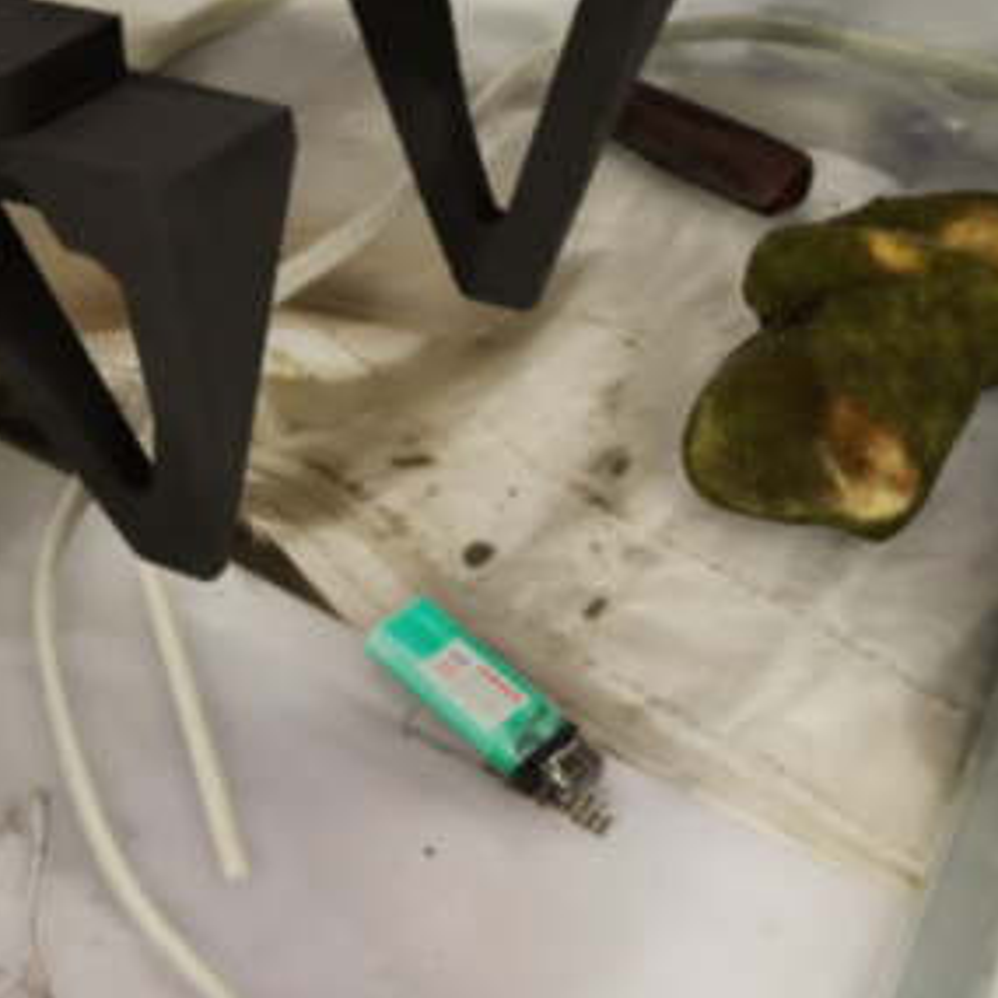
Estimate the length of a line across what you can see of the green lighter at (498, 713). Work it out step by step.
True size: about 8.1 cm
Edge pixels: (389, 617), (585, 791)
Size in the image = sqrt((585 - 389)^2 + (791 - 617)^2) = 262 px
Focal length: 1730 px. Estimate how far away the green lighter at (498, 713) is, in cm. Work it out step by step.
Distance = focal length * true size / size in the image = 1730 * 8.1 / 262 = 53.5 cm
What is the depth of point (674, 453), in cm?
59.1
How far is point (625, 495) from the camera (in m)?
0.576
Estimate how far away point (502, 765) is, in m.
0.496
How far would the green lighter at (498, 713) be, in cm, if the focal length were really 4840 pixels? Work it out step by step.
Distance = focal length * true size / size in the image = 4840 * 8.1 / 262 = 149.6 cm
